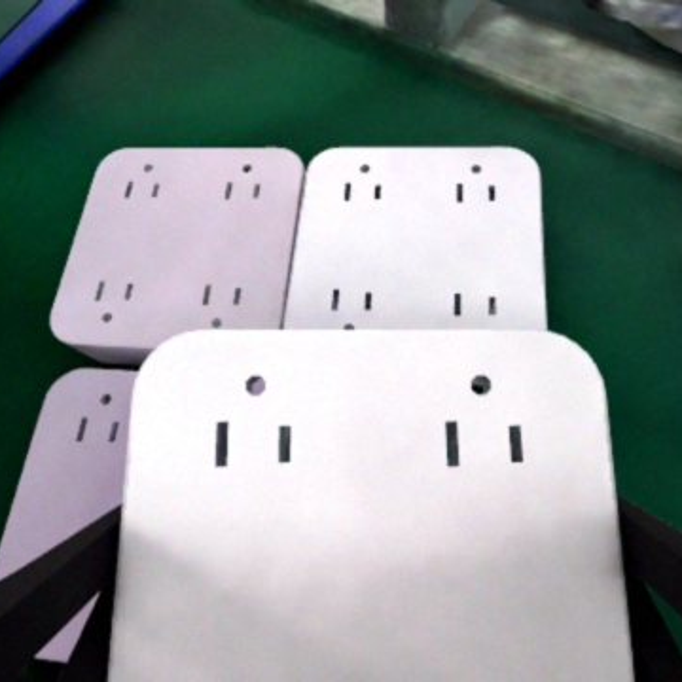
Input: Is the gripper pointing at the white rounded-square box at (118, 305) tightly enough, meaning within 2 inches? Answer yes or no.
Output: no
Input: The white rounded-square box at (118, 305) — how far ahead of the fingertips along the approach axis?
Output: 9.3 centimetres
